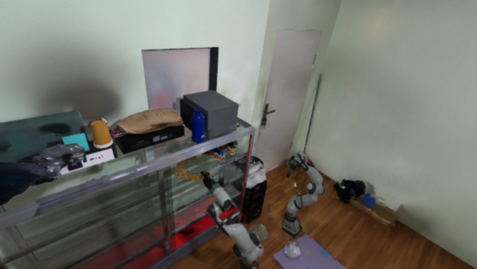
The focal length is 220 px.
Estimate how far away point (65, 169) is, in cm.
120.5
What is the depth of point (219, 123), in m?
1.653
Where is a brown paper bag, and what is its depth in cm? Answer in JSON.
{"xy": [150, 118], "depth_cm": 146.0}
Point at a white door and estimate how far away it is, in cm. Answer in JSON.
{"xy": [299, 60], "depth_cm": 264.4}
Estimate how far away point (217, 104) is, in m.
1.643
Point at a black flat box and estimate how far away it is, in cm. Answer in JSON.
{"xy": [167, 133], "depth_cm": 155.7}
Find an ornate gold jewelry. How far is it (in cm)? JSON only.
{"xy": [184, 176], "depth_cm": 164.4}
